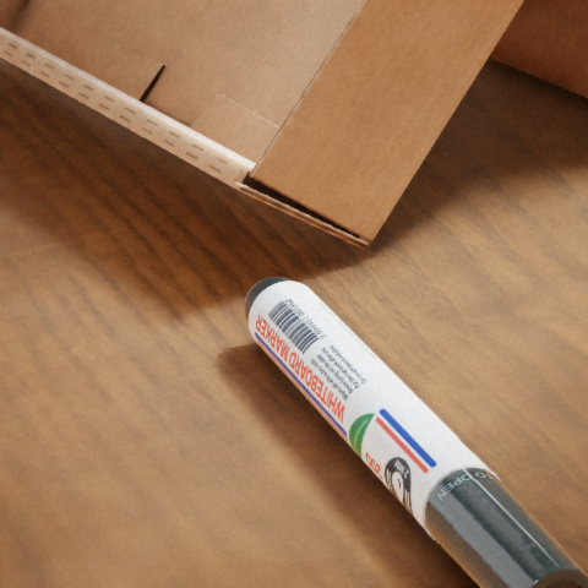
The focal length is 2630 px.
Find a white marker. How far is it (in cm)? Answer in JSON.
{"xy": [374, 403], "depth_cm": 49.2}
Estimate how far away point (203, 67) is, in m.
0.665
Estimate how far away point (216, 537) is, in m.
0.482
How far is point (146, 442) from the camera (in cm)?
51.9
